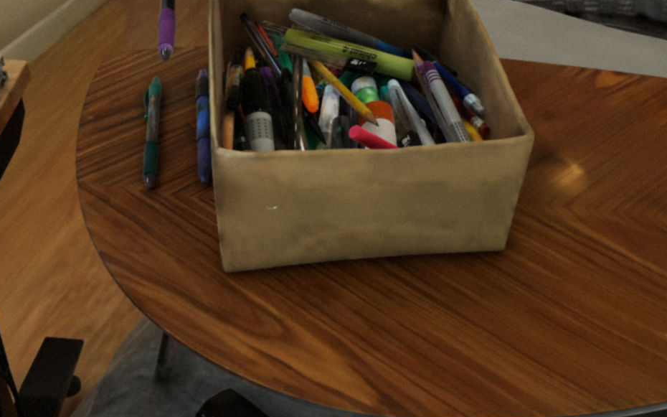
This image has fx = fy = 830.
Let me know the depth of the lead case at pixel (364, 67). Give it in millimeters.
Around 654 mm.
Estimate depth: the thick marker at pixel (262, 120). Give it in millimeters.
Around 588 mm.
Which one's further back, the purple-grip pen at pixel (166, 49) or the yellow pencil at pixel (360, 106)?
The yellow pencil.
Let me know the depth of the surface at (332, 164). Give it in millimeters.
Around 499 mm.
